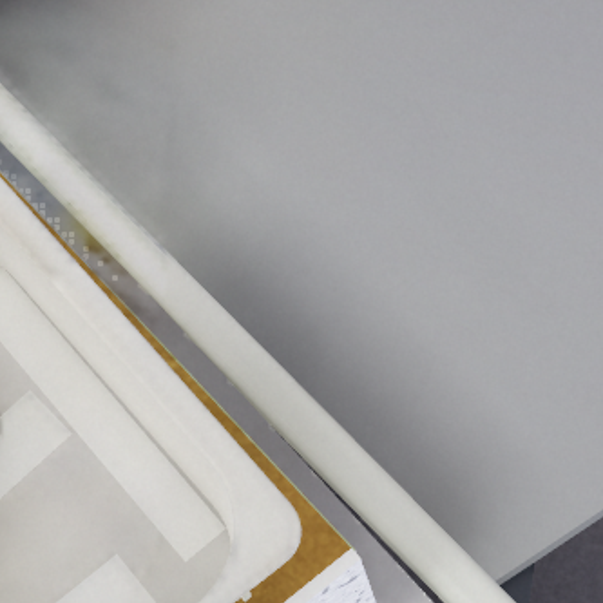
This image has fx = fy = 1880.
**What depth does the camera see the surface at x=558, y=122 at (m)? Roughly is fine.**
1.7 m.

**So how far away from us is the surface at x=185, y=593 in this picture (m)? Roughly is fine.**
1.4 m.

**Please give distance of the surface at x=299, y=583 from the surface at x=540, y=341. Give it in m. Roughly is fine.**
0.4 m.

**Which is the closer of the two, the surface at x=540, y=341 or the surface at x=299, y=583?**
The surface at x=299, y=583.

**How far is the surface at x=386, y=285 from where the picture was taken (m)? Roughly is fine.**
1.7 m.

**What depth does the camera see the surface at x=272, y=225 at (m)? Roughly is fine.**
1.7 m.

